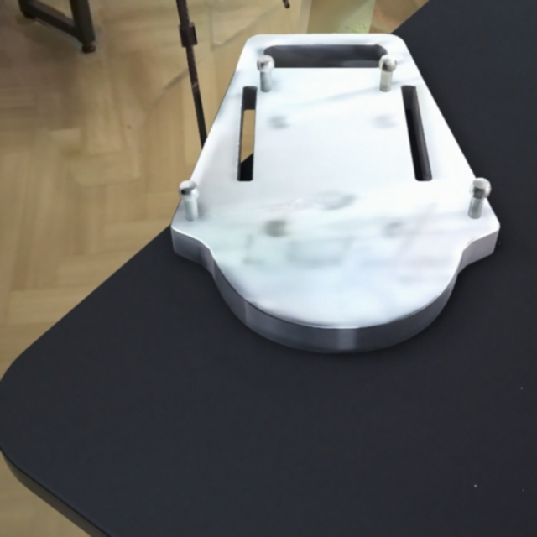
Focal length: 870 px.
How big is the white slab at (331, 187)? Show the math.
Actual span ≈ 19.0 cm
Edge pixels: (209, 131), (484, 257)
Span in the image = √((484 − 209)² + (257 − 131)²) = 302 px
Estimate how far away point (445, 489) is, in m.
0.403
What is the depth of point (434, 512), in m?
0.395
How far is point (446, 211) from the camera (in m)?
0.503
